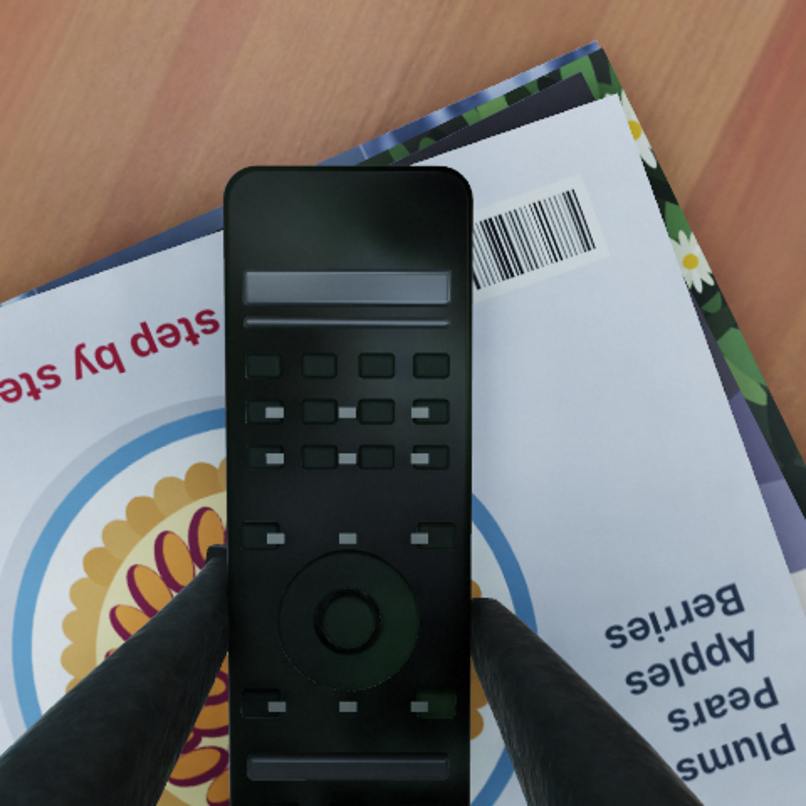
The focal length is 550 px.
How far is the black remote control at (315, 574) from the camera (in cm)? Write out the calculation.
Real size: about 4.2 cm
Edges: (226, 574), (471, 574)
Apparent size = 471 - 226 = 245 px
Distance = focal length * real size / apparent size = 550 * 4.2 / 245 = 9.4 cm
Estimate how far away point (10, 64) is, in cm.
15.4
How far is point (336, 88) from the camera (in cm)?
15.6
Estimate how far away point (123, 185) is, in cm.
15.6
